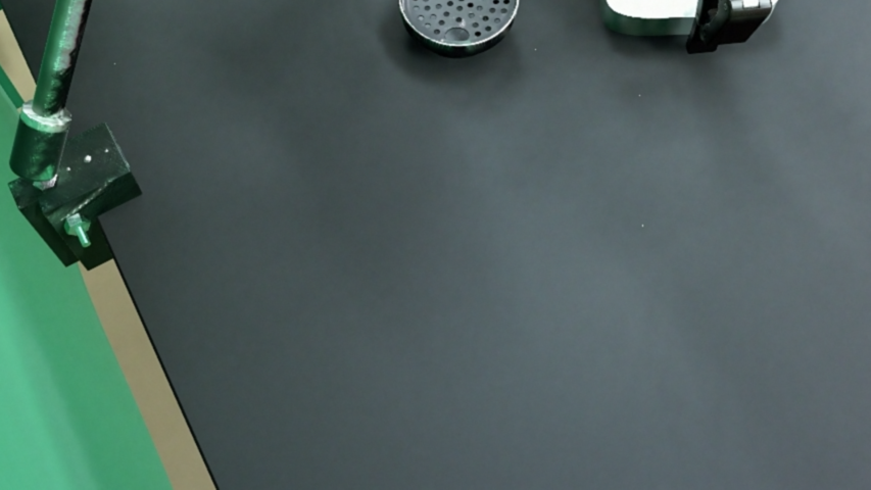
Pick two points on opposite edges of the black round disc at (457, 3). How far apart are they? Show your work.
True size ≈ 8.9 cm
Endpoints: (398, 3), (518, 3)
Apparent size = 518 - 398 = 120 px
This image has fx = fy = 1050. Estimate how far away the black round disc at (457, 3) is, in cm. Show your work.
Distance from the camera = focal length × true size / apparent size = 1050 × 8.9 / 120 = 77.9 cm
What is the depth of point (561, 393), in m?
0.68
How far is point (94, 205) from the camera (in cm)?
74.5
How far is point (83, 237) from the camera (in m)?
0.73
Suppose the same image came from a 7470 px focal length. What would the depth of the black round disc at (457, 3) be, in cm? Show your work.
Distance from the camera = focal length × true size / apparent size = 7470 × 8.9 / 120 = 554.0 cm
